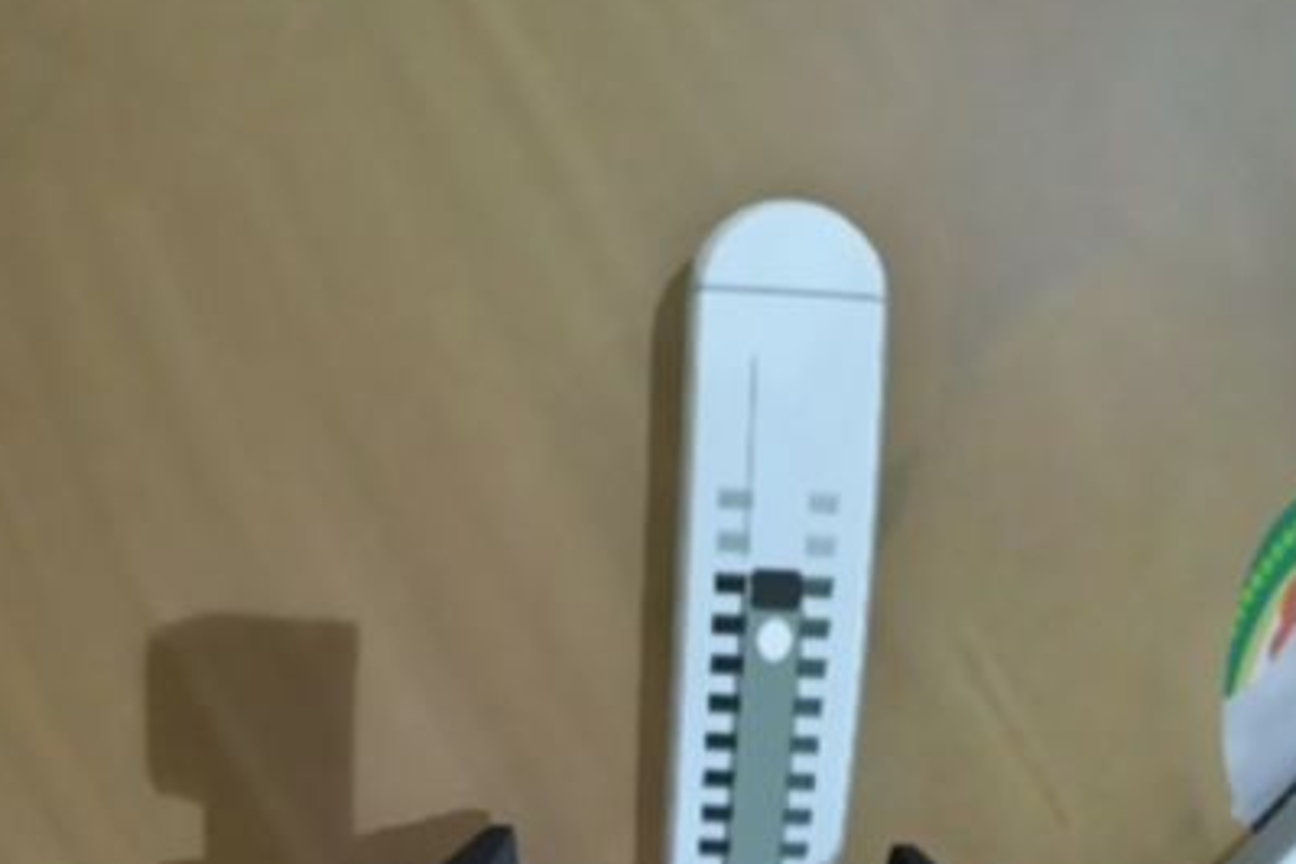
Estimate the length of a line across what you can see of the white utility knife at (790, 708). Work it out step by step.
Real size ≈ 2.3 cm
Endpoints: (669, 703), (860, 712)
Size in pixels = √((860 - 669)² + (712 - 703)²) = 191 px
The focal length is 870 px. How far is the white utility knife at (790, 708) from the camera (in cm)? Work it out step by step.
Depth = focal length · real size / size in pixels = 870 · 2.3 / 191 = 10.5 cm
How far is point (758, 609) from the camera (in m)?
0.099
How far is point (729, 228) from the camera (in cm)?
9.3
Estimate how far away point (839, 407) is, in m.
0.095
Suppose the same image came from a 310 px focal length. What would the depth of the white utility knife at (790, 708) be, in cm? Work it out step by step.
Depth = focal length · real size / size in pixels = 310 · 2.3 / 191 = 3.7 cm
